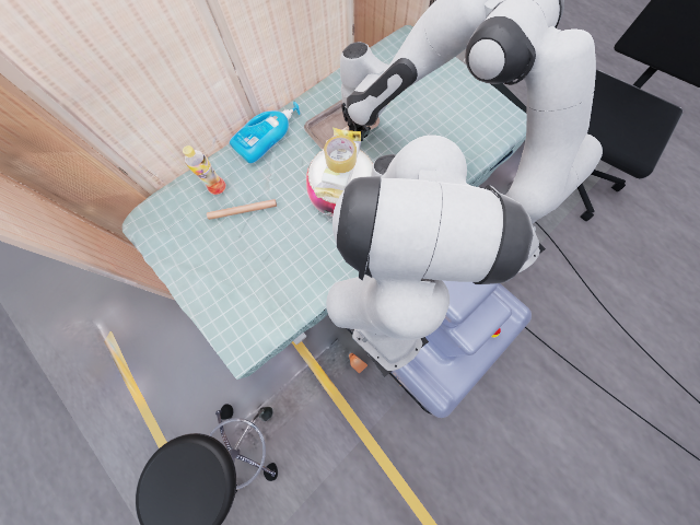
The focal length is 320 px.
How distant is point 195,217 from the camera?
3.657ft

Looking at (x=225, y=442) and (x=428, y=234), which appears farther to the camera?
(x=225, y=442)

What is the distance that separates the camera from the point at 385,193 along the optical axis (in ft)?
1.07

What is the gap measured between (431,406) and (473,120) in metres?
1.14

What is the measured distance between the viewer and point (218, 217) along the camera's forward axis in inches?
43.51

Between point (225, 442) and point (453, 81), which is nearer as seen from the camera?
point (453, 81)

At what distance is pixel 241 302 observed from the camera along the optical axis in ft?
3.37

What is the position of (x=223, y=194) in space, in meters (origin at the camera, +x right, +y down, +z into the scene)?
(-0.458, -0.248, 1.148)

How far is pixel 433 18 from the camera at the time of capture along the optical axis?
0.63 meters

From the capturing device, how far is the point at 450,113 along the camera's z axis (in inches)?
48.55

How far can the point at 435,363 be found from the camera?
52.69 inches

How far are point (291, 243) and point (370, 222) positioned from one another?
0.80 meters

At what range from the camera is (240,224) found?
111.1 centimetres

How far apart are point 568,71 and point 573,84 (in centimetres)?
2.6

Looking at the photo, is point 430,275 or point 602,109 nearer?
point 430,275

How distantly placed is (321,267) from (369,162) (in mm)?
376

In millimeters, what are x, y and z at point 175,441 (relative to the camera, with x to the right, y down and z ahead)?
(-583, 598, 1060)
